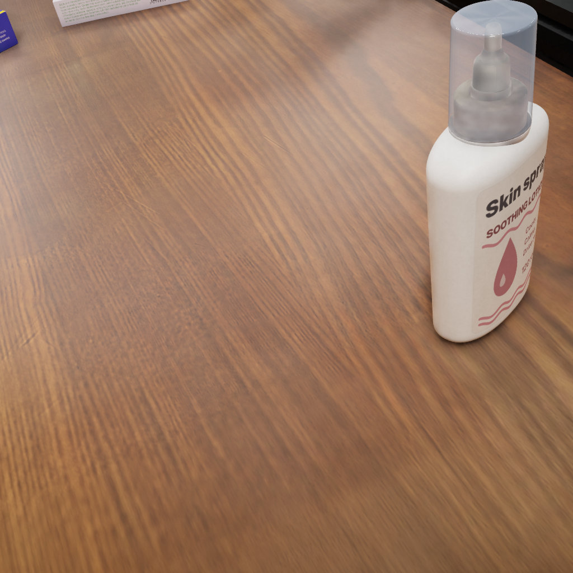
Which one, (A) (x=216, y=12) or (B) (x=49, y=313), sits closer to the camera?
(B) (x=49, y=313)

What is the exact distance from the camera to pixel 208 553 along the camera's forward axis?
0.29 meters

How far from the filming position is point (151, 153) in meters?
0.51

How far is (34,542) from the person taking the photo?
306 millimetres

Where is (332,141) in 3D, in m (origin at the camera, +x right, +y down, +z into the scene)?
(0.029, -0.092, 0.489)

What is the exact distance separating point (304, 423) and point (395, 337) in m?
0.06

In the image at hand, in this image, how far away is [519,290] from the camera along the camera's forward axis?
0.35m

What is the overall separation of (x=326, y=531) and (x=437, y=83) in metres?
0.34

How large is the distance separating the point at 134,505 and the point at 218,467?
0.120 ft

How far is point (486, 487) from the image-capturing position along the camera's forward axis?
29.2 centimetres

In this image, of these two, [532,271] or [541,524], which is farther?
[532,271]

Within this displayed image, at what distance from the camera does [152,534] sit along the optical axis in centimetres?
30.0

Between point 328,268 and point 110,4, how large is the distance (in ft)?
1.39

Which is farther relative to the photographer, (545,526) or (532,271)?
(532,271)

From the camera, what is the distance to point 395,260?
396mm

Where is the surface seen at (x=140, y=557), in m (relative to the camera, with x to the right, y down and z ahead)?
(-0.055, 0.103, 0.294)

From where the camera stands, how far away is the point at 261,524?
0.971 feet
